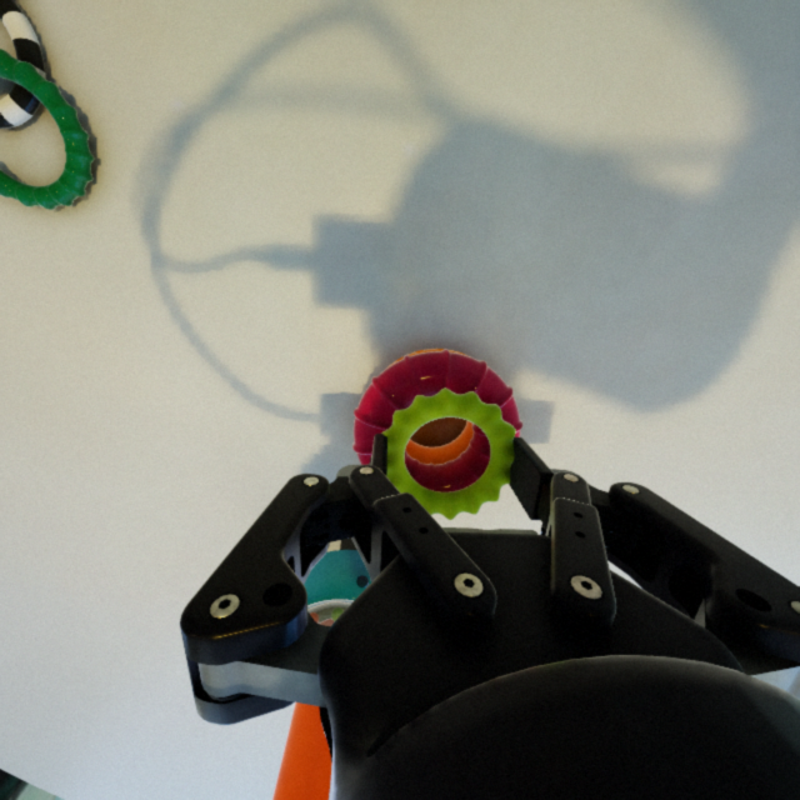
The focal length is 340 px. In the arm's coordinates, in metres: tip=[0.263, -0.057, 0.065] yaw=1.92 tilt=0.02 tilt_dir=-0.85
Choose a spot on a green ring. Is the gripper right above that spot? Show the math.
Green ring: at (65, 121)
Going straight down, the gripper lands at: (433, 410)
Gap right in the picture ≈ -0.191 m
Gap up in the picture ≈ 0.143 m
Picture right, in the arm's axes = (cos(yaw), sin(yaw)) = (cos(1.92), sin(1.92)) = (-0.342, 0.940)
Picture up, in the arm's axes = (-sin(yaw), cos(yaw)) = (-0.940, -0.342)
Move = gap right × picture right + gap up × picture up = -0.191 × (-0.342, 0.940) + 0.143 × (-0.940, -0.342) = (-0.069, -0.228) m
Target = tip + move = (0.263, -0.057) + (-0.069, -0.228) = (0.194, -0.285) m
Length of the move = √((-0.069)² + (-0.228)²) = 0.238 m
Lined up (within 0.02 m)? 0.238 ≥ 0.02, so no
